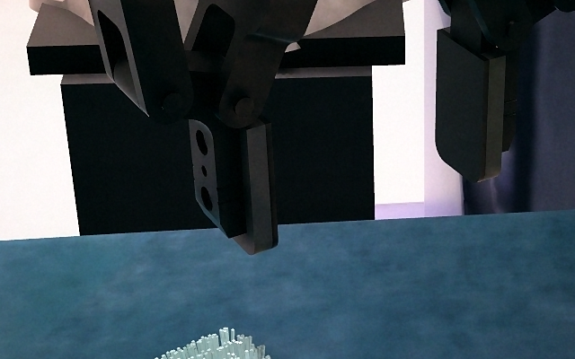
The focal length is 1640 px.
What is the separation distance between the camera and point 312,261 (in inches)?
23.68

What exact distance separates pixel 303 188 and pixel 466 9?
1.147ft

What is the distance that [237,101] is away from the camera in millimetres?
380

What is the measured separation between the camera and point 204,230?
62.4cm

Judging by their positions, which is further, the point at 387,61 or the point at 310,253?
the point at 387,61

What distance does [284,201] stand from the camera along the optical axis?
767 millimetres

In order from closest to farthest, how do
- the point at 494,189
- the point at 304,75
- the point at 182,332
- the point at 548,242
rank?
the point at 182,332
the point at 548,242
the point at 304,75
the point at 494,189

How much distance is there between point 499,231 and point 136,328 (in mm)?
142

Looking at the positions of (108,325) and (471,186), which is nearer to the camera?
(108,325)

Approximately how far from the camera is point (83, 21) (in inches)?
29.92

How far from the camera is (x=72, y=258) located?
611 millimetres

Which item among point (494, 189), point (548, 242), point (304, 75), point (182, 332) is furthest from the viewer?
point (494, 189)

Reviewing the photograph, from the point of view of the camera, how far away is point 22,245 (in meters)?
0.620

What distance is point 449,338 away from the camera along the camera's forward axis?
0.557 m

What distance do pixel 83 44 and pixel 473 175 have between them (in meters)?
0.342

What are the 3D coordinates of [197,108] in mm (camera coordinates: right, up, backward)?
(-21, 17, -383)

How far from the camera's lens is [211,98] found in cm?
38.3

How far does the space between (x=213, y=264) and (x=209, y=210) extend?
199 mm

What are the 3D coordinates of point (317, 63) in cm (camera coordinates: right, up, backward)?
(1.4, 5.2, -74.0)

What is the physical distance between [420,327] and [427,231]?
0.062 metres

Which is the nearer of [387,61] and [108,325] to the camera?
[108,325]

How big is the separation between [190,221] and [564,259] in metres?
0.231

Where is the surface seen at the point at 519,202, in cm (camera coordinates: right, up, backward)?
(12.0, -1.2, -84.6)
